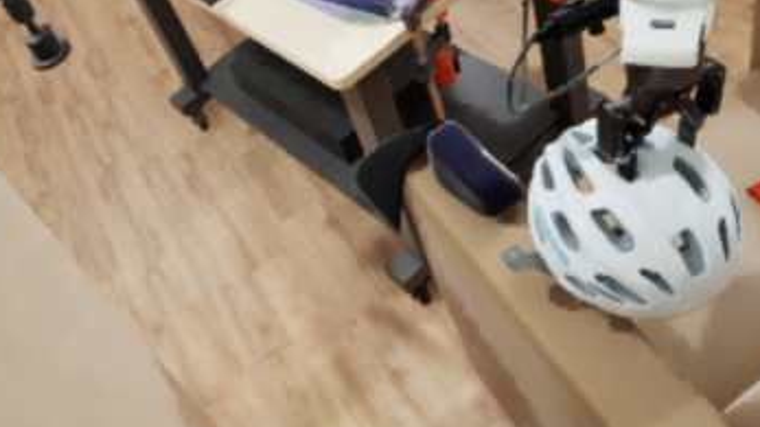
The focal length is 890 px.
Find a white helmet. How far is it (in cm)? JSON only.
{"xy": [680, 187], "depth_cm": 91.3}
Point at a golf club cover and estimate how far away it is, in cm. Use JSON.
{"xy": [447, 143], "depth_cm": 117.2}
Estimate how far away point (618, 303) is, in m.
0.95
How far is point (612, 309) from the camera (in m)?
0.96
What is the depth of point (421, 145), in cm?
126.6
